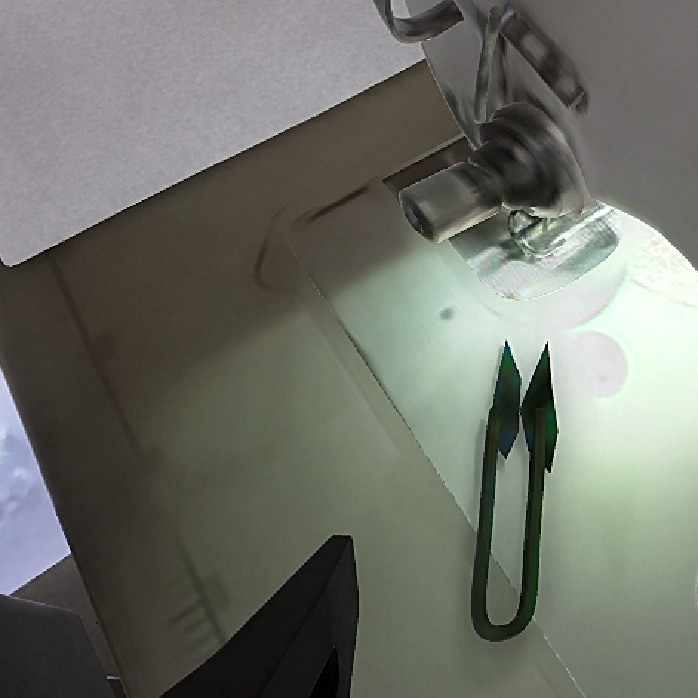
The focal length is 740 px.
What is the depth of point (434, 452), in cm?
25.4
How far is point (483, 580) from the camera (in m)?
0.224
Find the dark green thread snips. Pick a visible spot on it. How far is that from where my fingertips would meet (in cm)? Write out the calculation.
Where the fingertips would meet: pixel (524, 563), depth ≈ 10.8 cm
Dark green thread snips: pixel (537, 399), depth ≈ 25.6 cm
Forward = object depth - fingertip depth = 25.6 - 10.8 = 14.8 cm
Right of the fingertips ≈ 1.8 cm
Down from the fingertips ≈ 0.2 cm
Distance = √(forward² + right² + down²) = √(14.8² + 1.8² + 0.2²) = 14.9 cm
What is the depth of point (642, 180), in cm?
13.5
